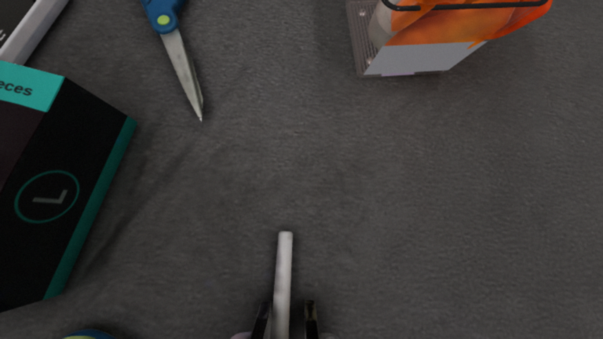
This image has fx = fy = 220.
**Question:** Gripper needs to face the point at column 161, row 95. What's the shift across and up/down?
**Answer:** left 107 millimetres; up 160 millimetres

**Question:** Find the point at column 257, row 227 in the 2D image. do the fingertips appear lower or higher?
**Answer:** lower

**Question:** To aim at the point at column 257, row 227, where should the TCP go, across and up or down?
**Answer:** left 24 millimetres; up 55 millimetres

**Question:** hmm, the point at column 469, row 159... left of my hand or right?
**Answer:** right

